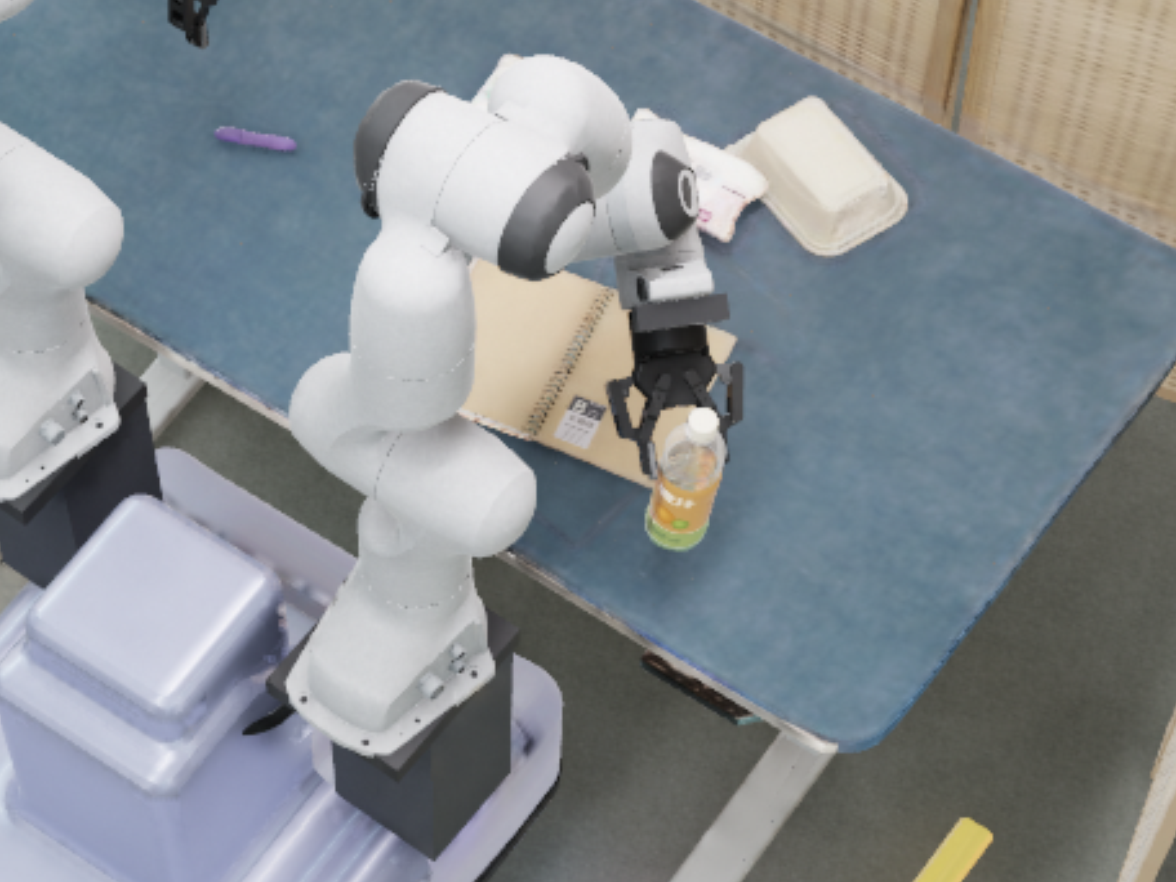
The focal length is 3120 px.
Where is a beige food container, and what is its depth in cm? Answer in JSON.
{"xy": [803, 181], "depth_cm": 337.3}
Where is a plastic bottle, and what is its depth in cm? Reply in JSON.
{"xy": [702, 468], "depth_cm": 302.7}
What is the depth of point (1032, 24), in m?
3.606
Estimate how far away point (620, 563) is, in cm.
323.4
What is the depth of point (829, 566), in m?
3.218
